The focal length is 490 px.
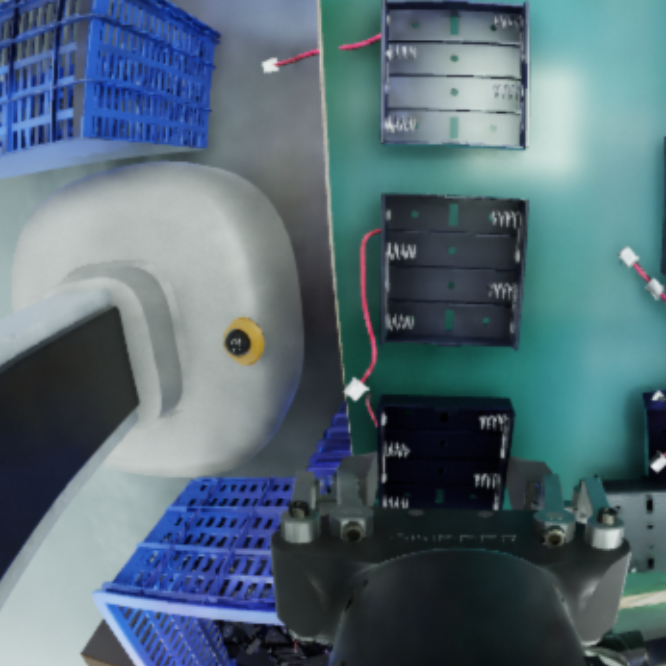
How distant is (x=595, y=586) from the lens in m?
0.089

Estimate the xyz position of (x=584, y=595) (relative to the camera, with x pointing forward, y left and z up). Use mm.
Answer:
(88, -54, -58)

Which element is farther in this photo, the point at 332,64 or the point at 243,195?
the point at 243,195

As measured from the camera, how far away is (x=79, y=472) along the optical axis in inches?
21.14

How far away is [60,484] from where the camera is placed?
476 millimetres

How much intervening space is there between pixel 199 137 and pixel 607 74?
0.852 m

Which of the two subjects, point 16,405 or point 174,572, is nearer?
point 16,405

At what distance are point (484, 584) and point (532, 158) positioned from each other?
17.3 centimetres

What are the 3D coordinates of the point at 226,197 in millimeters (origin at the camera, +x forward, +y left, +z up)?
(709, 162, 201)

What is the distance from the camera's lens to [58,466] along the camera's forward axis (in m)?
0.480

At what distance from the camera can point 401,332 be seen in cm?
21.7

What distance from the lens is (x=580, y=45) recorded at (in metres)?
0.167

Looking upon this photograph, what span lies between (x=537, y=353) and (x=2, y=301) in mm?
1383

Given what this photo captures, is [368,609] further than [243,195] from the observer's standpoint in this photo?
No

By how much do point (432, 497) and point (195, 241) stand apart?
22.50 inches

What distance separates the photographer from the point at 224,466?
82.4cm

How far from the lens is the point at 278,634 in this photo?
2.328 ft
